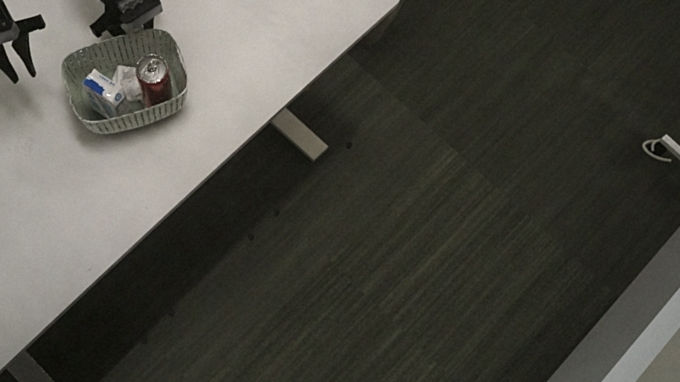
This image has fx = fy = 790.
does the red soda can located at column 161, row 88 exceed 0.71 metres in distance from the camera
Return a boolean.
True

Verify: the green basket located at column 96, row 119 has smaller depth from the camera than the spot at pixel column 612, row 281. Return a boolean.
True

what is distance of the spot at pixel column 62, row 228 to the camera
It's roughly 1.38 metres from the lens.

From where this photo was taken, how far away is the spot at pixel column 452, row 202?
2.29 metres from the camera.

The spot at pixel column 273, row 42 is how far from the camera?
Close to 1.55 metres.

Out of the spot at pixel column 165, row 53 and the spot at pixel column 110, row 369, which is closer in?
It's the spot at pixel column 165, row 53.

Quick one: depth of the spot at pixel column 565, row 276?
Looks like 2.26 metres.

